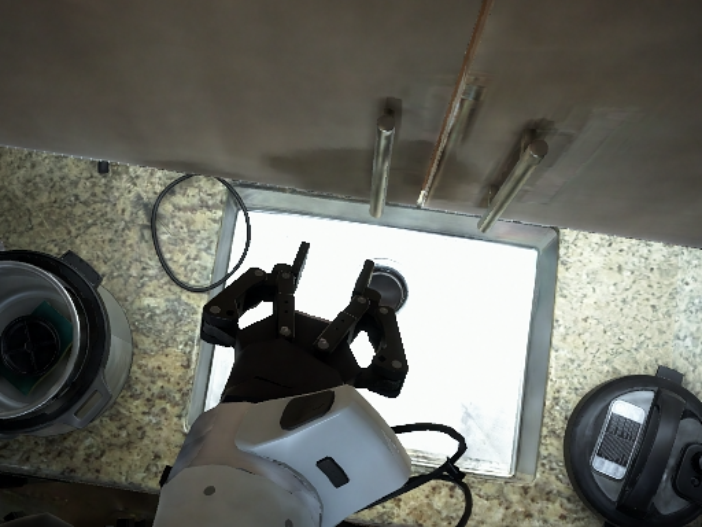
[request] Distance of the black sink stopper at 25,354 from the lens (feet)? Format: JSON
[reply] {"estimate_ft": 4.2}
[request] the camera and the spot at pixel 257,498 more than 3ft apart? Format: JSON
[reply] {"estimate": false}
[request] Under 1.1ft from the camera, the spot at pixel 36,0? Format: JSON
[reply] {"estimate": false}
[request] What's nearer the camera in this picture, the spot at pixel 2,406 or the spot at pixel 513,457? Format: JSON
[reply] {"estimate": "spot at pixel 2,406"}
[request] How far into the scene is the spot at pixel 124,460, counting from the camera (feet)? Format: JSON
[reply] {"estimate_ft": 4.4}
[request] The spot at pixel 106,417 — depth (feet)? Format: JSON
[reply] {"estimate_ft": 4.5}
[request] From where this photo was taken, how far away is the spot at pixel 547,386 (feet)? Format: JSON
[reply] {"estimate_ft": 4.5}
